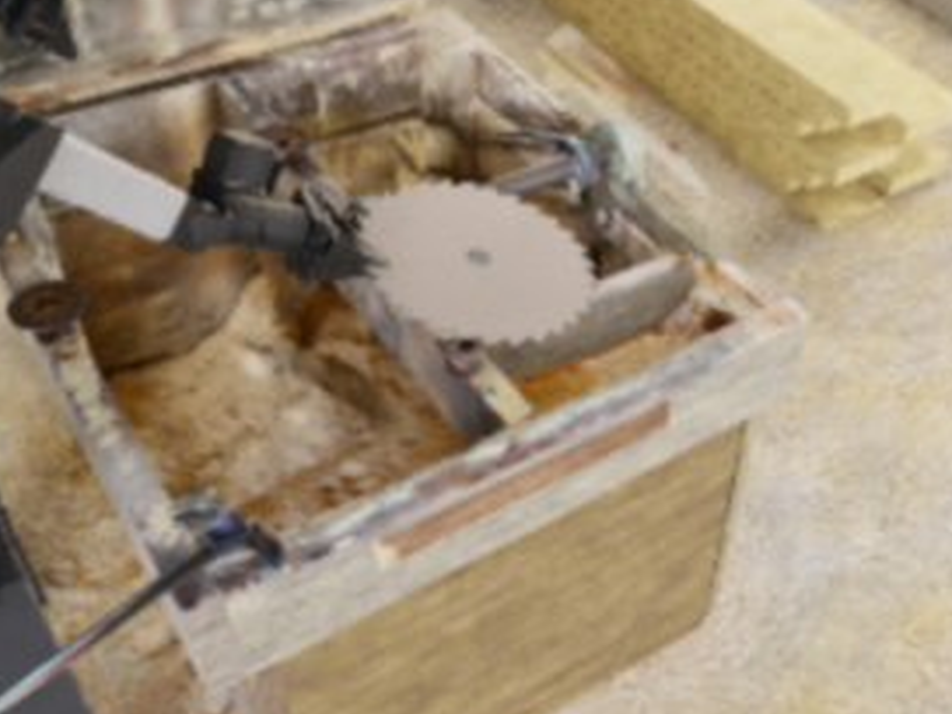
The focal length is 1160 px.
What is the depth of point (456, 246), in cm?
143.0
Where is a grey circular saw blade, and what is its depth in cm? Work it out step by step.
Location: (456, 299)
Endpoints: (357, 231), (594, 294)
Size in pixels = √((594 - 357)² + (294 - 231)²) = 245 px
True size ≈ 29.9 cm
Distance from the camera = focal length × true size / size in pixels = 1160 × 29.9 / 245 = 141.6 cm
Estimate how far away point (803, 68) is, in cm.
261.6
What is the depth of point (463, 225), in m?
1.46
